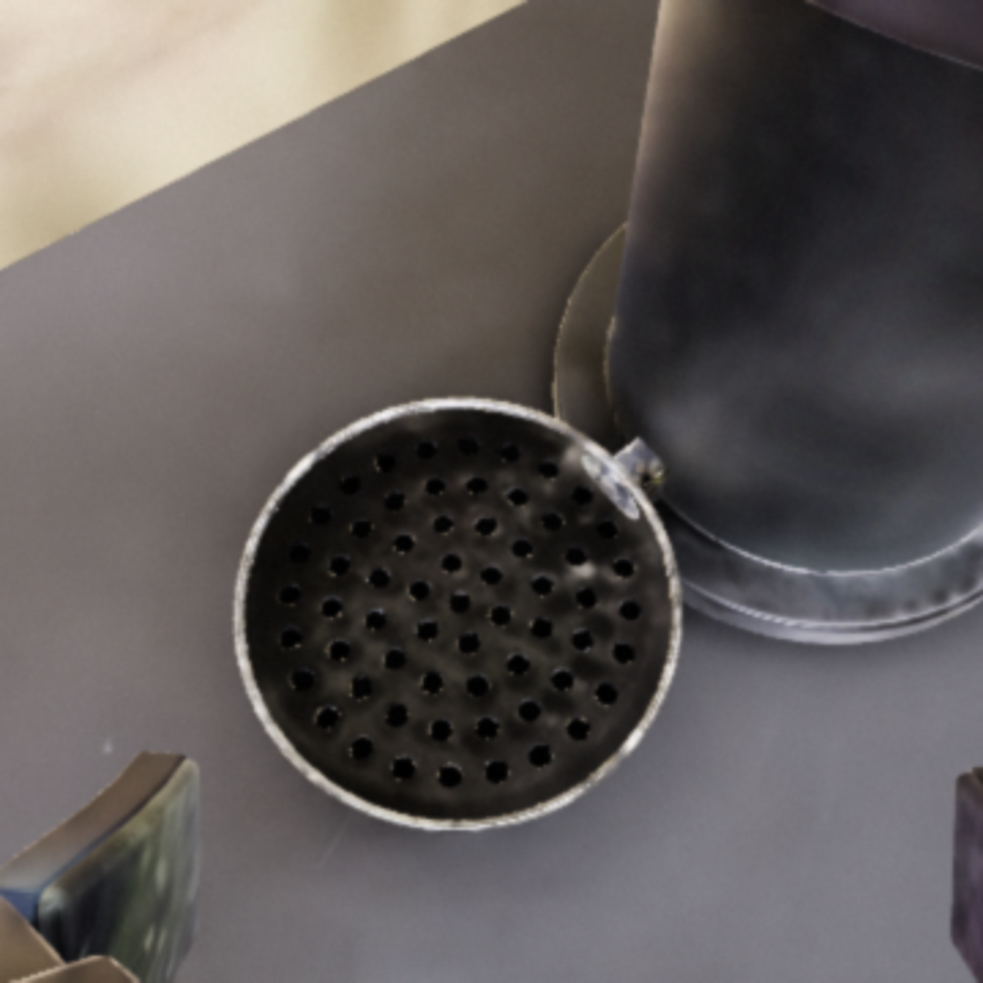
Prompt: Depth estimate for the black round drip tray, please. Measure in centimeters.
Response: Maybe 25.3 centimetres.

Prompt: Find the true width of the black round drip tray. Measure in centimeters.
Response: I'd put it at 9.0 centimetres.

